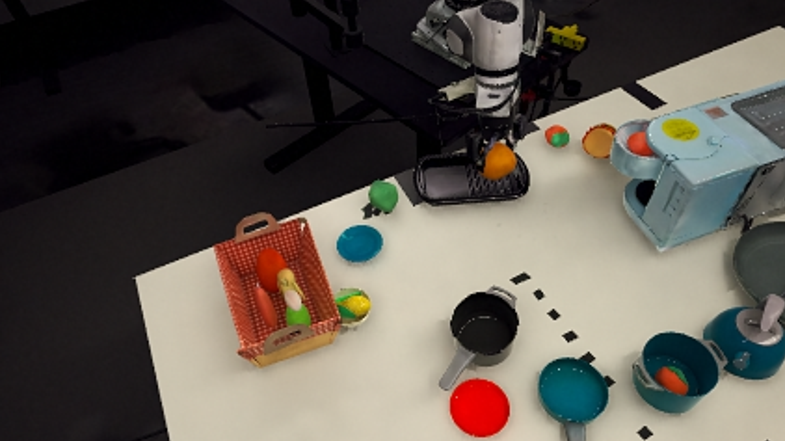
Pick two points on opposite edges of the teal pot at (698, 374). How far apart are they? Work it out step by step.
Actual size ≈ 13.7 cm
Edge pixels: (645, 400), (705, 340)
Size in the image = √((705 − 645)² + (400 − 340)²) = 85 px
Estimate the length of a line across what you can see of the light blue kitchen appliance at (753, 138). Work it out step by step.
Actual size ≈ 24.3 cm
Edge pixels: (738, 93), (777, 210)
Size in the image = √((777 − 738)² + (210 − 93)²) = 123 px
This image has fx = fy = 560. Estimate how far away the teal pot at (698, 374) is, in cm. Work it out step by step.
Depth = focal length × actual size ÷ size in the image = 560 × 13.7 ÷ 85 = 90.3 cm
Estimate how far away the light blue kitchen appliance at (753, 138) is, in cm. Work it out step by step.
Depth = focal length × actual size ÷ size in the image = 560 × 24.3 ÷ 123 = 110.6 cm
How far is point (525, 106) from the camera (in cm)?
167.2
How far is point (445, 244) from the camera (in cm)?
119.0
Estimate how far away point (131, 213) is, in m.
2.374
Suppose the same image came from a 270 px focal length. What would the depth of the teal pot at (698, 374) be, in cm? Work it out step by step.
Depth = focal length × actual size ÷ size in the image = 270 × 13.7 ÷ 85 = 43.5 cm
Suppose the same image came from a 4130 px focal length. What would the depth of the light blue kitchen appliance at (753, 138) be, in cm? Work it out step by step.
Depth = focal length × actual size ÷ size in the image = 4130 × 24.3 ÷ 123 = 815.9 cm
